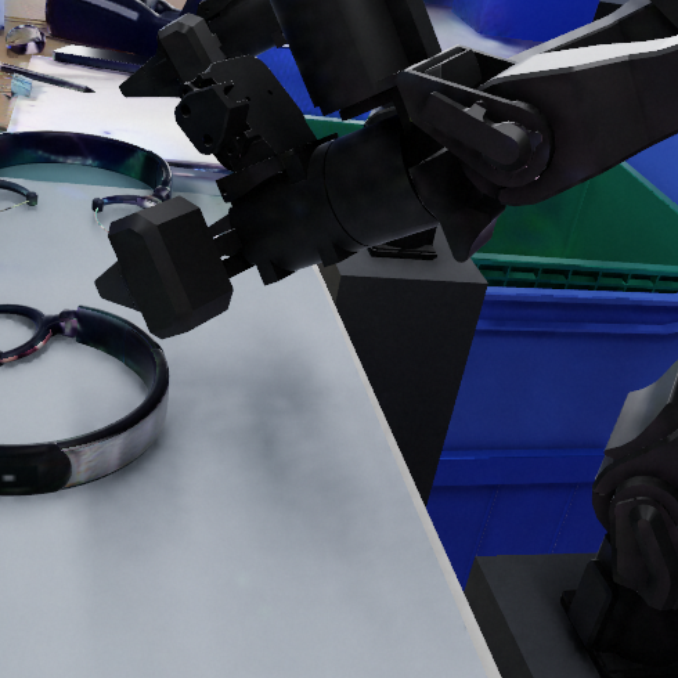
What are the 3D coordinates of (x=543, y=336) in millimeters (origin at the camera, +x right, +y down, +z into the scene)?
(251, -2, 1262)

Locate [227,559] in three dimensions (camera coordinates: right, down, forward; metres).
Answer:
(-0.061, 0.120, 0.552)

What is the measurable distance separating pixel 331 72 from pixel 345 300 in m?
0.448

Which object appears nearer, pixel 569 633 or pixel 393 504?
pixel 569 633

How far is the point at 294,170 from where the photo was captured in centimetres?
51.3

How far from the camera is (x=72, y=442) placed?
1.872 ft

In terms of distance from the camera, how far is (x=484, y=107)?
44.0 cm

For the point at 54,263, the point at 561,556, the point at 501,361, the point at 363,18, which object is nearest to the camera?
the point at 363,18

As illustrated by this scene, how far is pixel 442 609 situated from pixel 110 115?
0.740 metres

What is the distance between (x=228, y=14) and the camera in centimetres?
88.1

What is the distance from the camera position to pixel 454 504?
4.512ft

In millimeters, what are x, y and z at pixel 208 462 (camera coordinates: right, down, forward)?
(-80, 76, 624)

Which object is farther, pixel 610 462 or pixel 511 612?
pixel 511 612

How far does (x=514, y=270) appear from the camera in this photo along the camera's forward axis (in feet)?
4.084

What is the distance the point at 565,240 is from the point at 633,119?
4.423 ft

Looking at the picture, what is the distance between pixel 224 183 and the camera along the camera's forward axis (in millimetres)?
532

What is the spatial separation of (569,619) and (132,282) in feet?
0.988

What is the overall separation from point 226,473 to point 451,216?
0.227 m

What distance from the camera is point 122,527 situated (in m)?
0.561

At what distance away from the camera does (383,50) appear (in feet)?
1.545

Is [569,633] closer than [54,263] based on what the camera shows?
Yes

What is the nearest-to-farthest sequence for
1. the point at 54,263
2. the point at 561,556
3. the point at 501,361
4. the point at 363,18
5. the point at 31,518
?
the point at 363,18 → the point at 31,518 → the point at 561,556 → the point at 54,263 → the point at 501,361

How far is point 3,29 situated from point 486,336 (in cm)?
72.0
